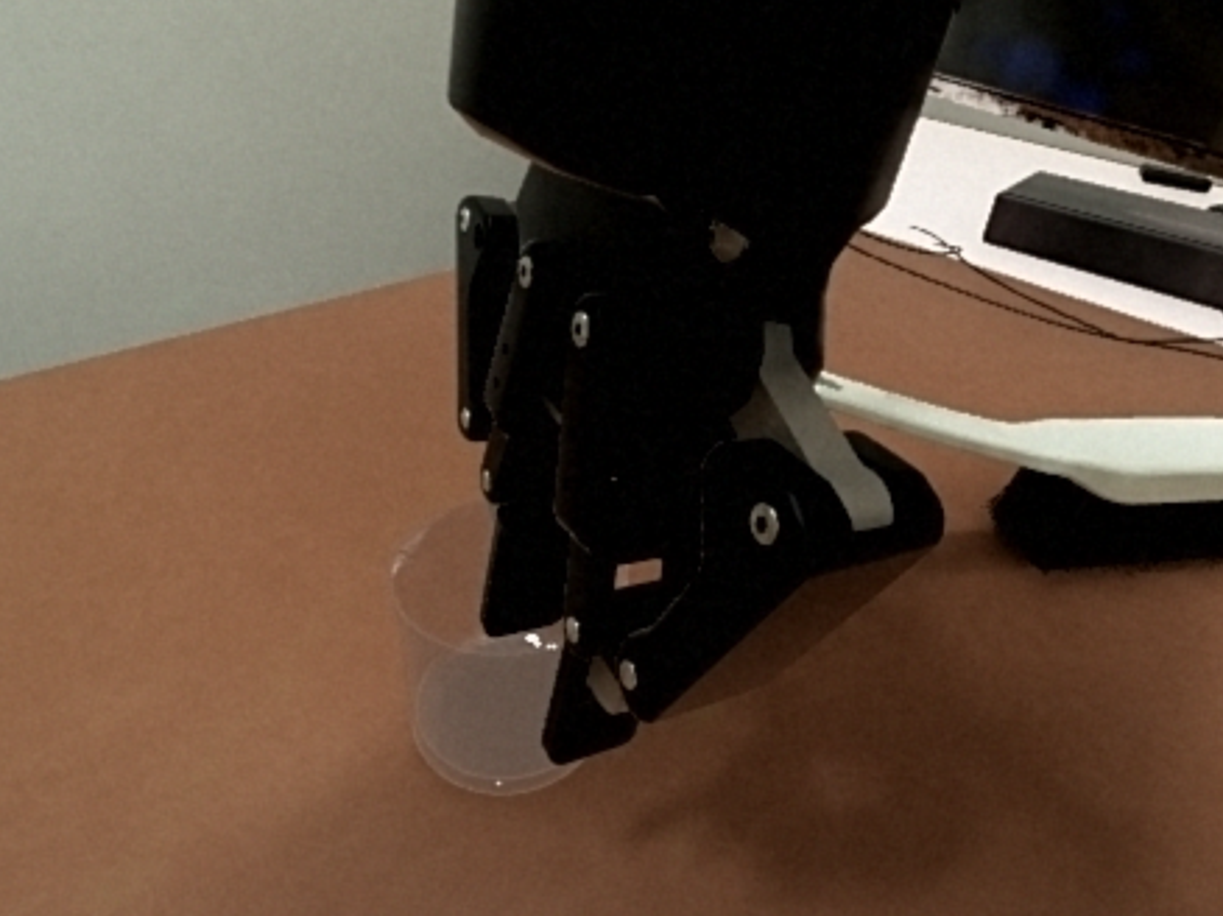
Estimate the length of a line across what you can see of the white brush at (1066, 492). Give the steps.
Physical span ≈ 6.2 cm
Edges: (1058, 569), (1075, 419)
Span in the image = √((1075 − 1058)² + (569 − 419)²) = 151 px
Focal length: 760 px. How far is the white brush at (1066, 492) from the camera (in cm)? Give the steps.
Distance from the camera = focal length × physical span ÷ span in the image = 760 × 6.2 ÷ 151 = 31.2 cm
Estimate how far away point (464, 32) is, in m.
0.105
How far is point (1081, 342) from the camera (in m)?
0.543
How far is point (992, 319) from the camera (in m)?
0.560
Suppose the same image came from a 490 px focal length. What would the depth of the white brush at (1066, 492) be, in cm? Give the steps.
Distance from the camera = focal length × physical span ÷ span in the image = 490 × 6.2 ÷ 151 = 20.1 cm
